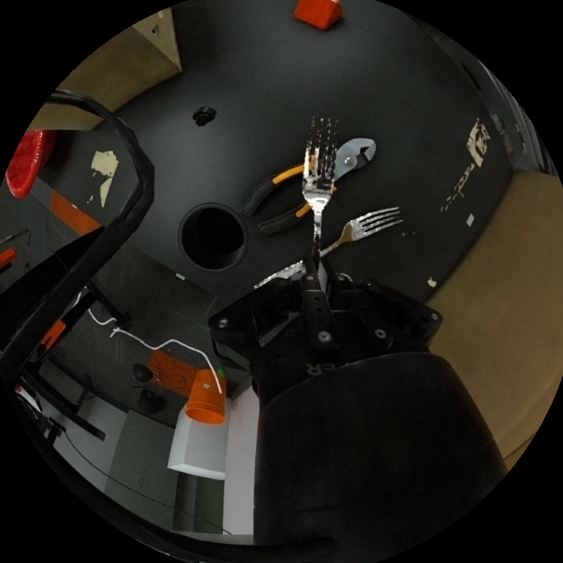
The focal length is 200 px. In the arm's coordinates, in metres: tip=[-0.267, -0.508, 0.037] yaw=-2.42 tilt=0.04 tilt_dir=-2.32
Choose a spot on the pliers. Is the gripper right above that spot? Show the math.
Pliers: pixel (350, 162)
Going straight down, the gripper lands at: (303, 245)
Gap right in the picture ≈ 0.040 m
Gap up in the picture ≈ 0.094 m
Picture right, in the arm's axes = (cos(yaw), sin(yaw)) = (cos(-2.42), sin(-2.42)) = (-0.751, -0.661)
Picture up, in the arm's axes = (-sin(yaw), cos(yaw)) = (0.661, -0.751)
Move = gap right × picture right + gap up × picture up = 0.040 × (-0.751, -0.661) + 0.094 × (0.661, -0.751) = (0.032, -0.097) m
Goal = tip + move = (-0.267, -0.508) + (0.032, -0.097) = (-0.235, -0.605) m
Distance to move = √(0.032² + (-0.097)²) = 0.102 m
Lined up (within 0.02 m)? 0.102 ≥ 0.02, so no
